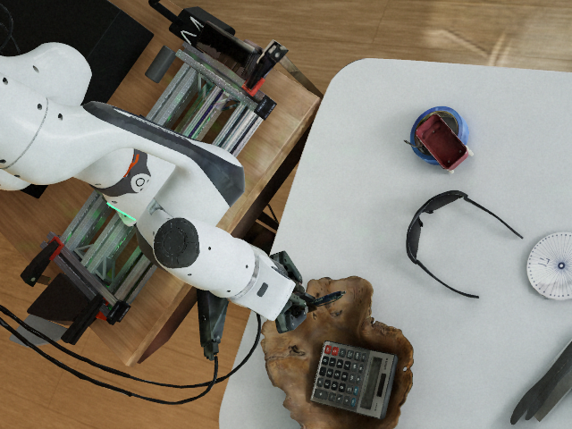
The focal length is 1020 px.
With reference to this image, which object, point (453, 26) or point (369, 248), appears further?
point (453, 26)

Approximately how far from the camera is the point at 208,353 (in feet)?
4.89

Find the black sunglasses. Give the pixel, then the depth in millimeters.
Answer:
[451, 197], 1639 millimeters

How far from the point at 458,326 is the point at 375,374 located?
0.15 meters

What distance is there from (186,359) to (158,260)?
1.42 meters

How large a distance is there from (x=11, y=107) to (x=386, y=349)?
27.14 inches

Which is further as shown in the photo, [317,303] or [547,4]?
[547,4]

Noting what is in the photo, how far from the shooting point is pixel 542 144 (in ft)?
5.24

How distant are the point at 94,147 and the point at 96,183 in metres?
0.45

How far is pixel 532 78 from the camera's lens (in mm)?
1644

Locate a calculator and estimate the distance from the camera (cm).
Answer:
[363,374], 159.6 cm

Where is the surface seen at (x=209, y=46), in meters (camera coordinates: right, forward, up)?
(-0.146, 1.951, 0.321)

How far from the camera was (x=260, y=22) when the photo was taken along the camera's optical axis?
9.884ft

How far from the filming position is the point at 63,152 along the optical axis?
1306mm

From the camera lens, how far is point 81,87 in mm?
1632

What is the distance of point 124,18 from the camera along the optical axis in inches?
80.98

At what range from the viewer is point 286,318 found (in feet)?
5.03

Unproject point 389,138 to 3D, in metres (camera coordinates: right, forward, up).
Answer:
(0.178, 1.755, 0.132)

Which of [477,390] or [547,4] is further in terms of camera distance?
[547,4]
